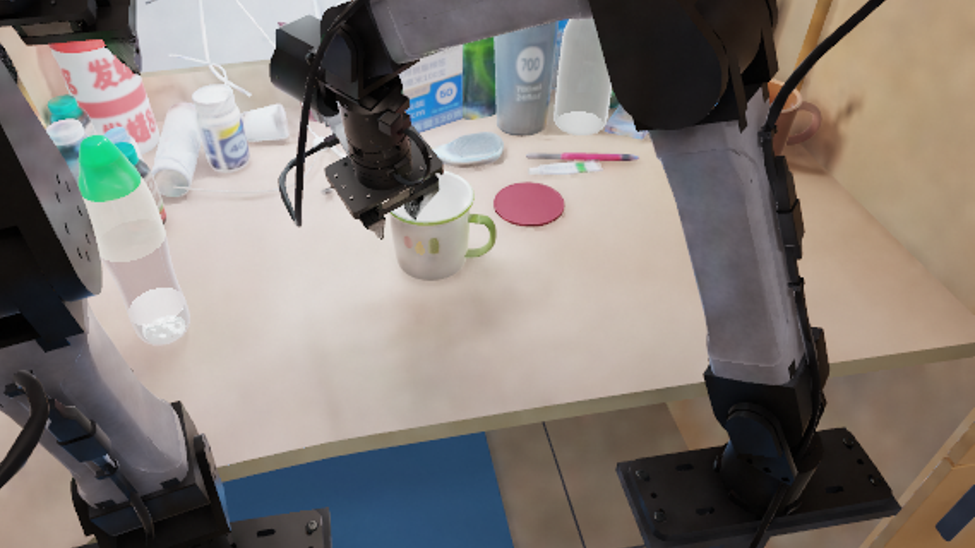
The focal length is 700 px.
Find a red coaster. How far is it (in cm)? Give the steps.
Position in the image: (542, 197)
Opposite edges: (493, 204), (565, 204)
Apparent span = 565 − 493 = 72 px
Physical span ≈ 9.0 cm
Depth = focal length × physical span / apparent span = 700 × 9.0 / 72 = 87.5 cm
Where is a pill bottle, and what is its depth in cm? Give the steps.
Position in the image: (221, 146)
Opposite edges: (218, 114), (230, 172)
Apparent span = √((230 − 218)² + (172 − 114)²) = 59 px
Physical span ≈ 8.4 cm
Depth = focal length × physical span / apparent span = 700 × 8.4 / 59 = 99.7 cm
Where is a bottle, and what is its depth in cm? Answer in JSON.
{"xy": [129, 245], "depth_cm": 63.4}
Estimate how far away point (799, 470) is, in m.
0.518
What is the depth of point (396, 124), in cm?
57.5
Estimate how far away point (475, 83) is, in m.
1.016
